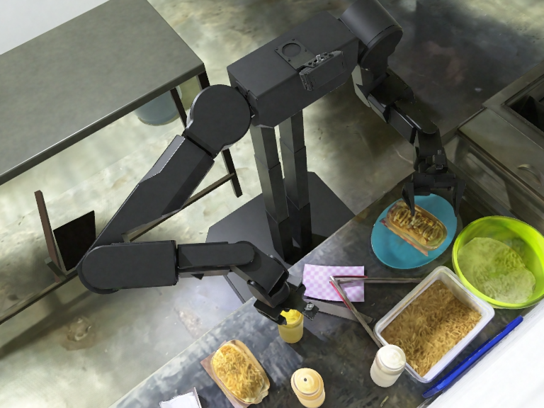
> Could you tell me how far apart the hot dog bun at [401, 221] and the surface at [319, 97] really are, in centimeters? No need to be exact.
48 cm.
> So how far away from us is the lime green bowl at [521, 231] in this picture, in centimeters? No need to be exact.
125 cm.
> i need the depth for the yellow mustard bottle at [292, 336]
Give it in centimeters. No need to be exact.
117 cm.
